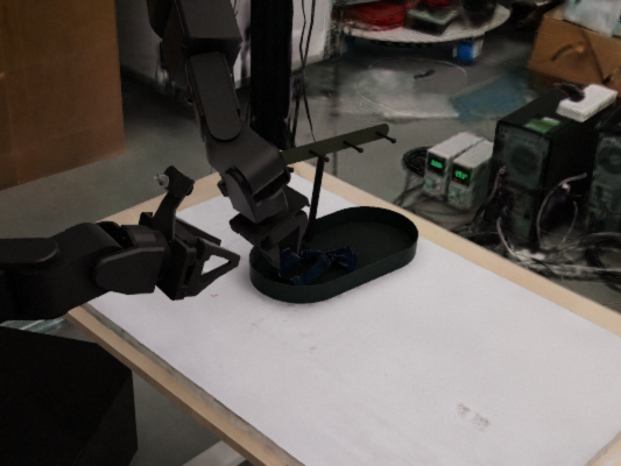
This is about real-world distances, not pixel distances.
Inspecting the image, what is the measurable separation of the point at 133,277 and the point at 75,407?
2.742 ft

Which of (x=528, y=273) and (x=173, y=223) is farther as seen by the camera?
(x=528, y=273)

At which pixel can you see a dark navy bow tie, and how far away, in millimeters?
[348, 260], 1476 millimeters

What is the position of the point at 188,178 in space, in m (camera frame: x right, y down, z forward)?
(-0.133, -0.059, 1.041)

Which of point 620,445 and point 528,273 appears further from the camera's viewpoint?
point 528,273

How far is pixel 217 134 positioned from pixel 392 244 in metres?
0.405

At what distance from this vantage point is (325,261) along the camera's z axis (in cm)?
145.4

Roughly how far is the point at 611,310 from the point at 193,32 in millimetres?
747

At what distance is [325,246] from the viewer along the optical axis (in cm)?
152.9

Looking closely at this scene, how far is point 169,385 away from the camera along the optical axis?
1269mm

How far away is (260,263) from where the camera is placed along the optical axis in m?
1.479

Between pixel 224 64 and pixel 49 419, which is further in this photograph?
pixel 49 419

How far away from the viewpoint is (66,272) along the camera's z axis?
0.976 meters

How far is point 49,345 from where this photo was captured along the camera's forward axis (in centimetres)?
192.2

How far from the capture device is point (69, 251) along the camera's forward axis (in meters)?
0.989

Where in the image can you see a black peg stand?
(383,253)

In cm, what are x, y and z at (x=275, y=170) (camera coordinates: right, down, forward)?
(-4.7, -8.3, 127.4)

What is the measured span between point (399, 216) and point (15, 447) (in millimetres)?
784

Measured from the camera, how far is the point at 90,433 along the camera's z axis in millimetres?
1713
